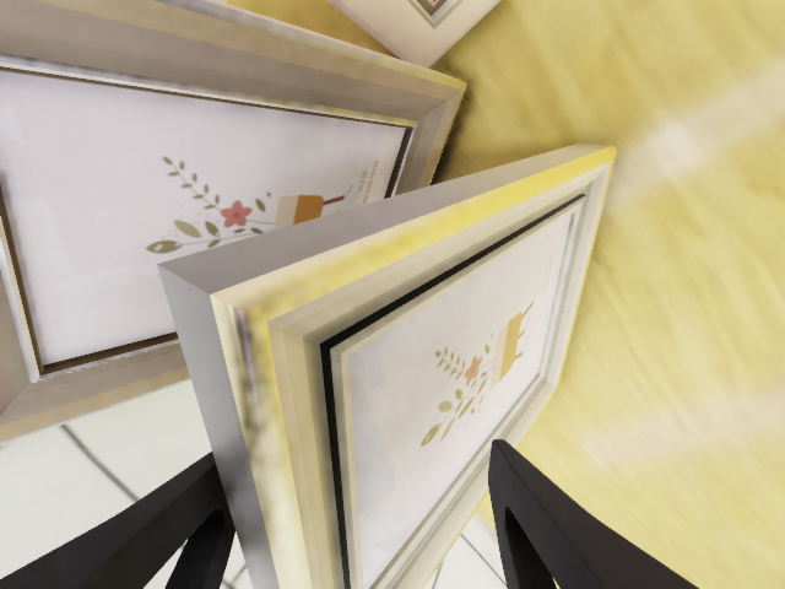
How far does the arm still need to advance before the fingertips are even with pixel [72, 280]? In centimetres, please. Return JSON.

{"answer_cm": 4.0}

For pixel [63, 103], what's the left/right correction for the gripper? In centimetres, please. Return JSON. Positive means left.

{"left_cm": 7.6}

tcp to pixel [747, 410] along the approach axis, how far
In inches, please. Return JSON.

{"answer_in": 3.9}

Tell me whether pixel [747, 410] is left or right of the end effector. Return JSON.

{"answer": "right"}

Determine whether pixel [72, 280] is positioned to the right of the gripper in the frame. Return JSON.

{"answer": false}

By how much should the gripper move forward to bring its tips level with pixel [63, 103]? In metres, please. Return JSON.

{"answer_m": 0.032}

